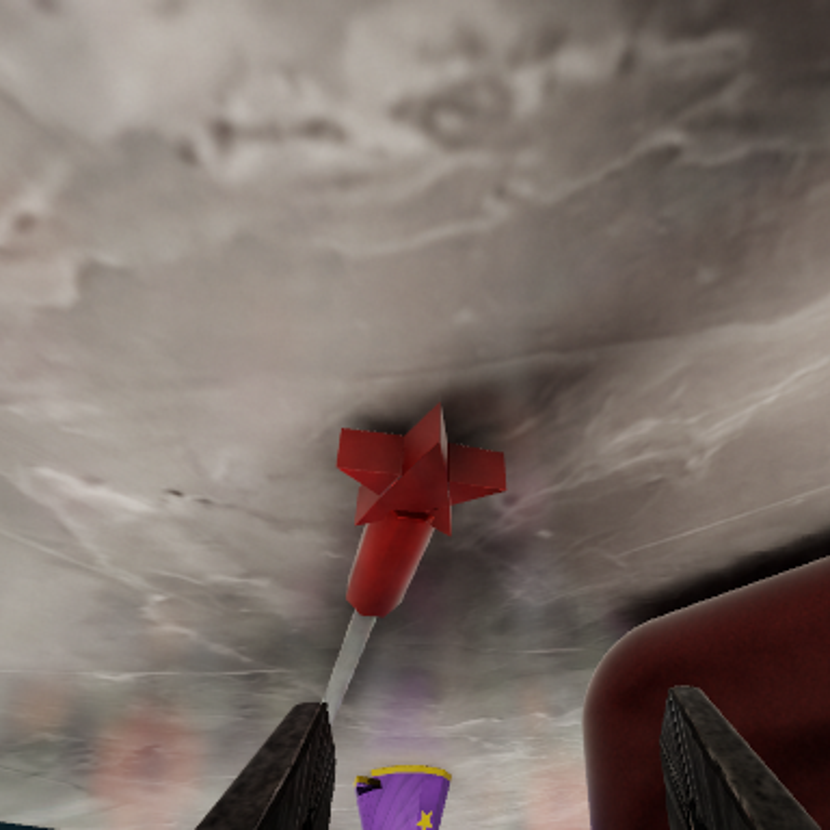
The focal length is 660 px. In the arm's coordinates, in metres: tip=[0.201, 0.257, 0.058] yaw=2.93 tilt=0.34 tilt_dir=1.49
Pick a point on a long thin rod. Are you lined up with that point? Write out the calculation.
Long thin rod: pixel (390, 506)
Where the gripper would land: (481, 426)
Offset right in the image ~ -0.020 m
Offset up in the image ~ -0.007 m
Image right, in the arm's axes = (cos(yaw), sin(yaw)) = (cos(2.93), sin(2.93)) = (-0.978, 0.210)
Image up, in the arm's axes = (-sin(yaw), cos(yaw)) = (-0.210, -0.978)
Move = offset right * image right + offset up * image up = -0.020 * (-0.978, 0.210) + (-0.007) * (-0.210, -0.978) = (0.021, 0.003) m
Target = tip + move = (0.201, 0.257) + (0.021, 0.003) = (0.222, 0.260) m
Length of the move = sqrt(0.021**2 + 0.003**2) = 0.021 m
Lined up (within 0.02 m)? 0.021 >= 0.02, so no
